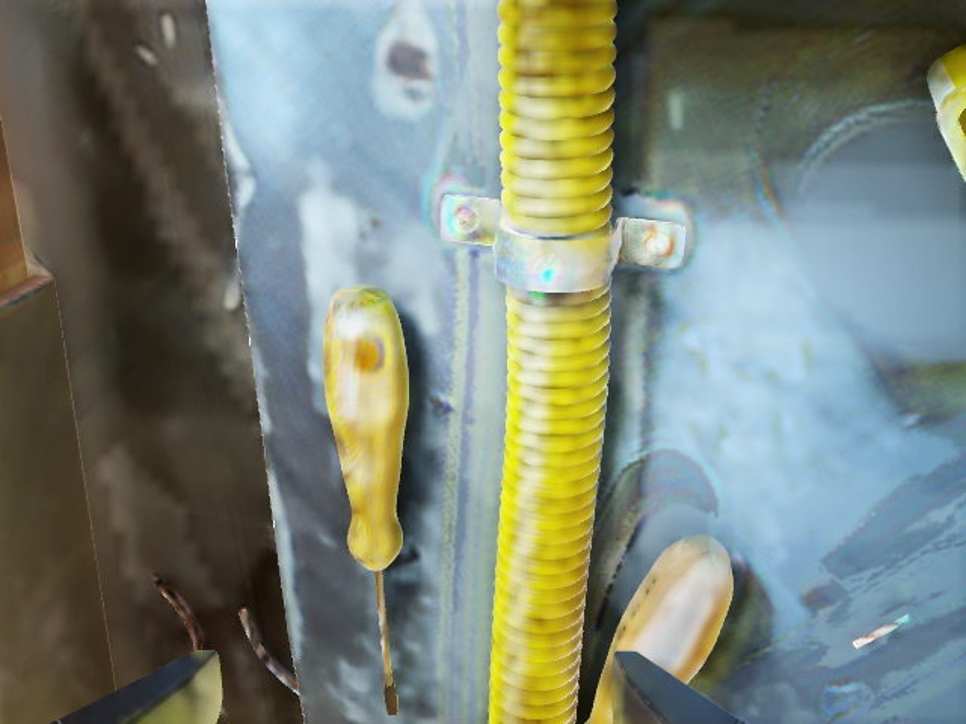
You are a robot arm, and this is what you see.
- Approach-axis distance from fingertips to the wire offcut near (269, 665), please.
- Something like 22.5 centimetres.
- What's the left-right and up-down distance between where the gripper is pointing and the metal clamp?
- Go 2.2 centimetres to the right and 5.1 centimetres up.
- Is the yellow conduit near (532, 665) less than 5 centimetres away from the gripper tips or not?
- No
- Report fingertip-to-point at (624, 288) range.
- The gap is 11.3 centimetres.
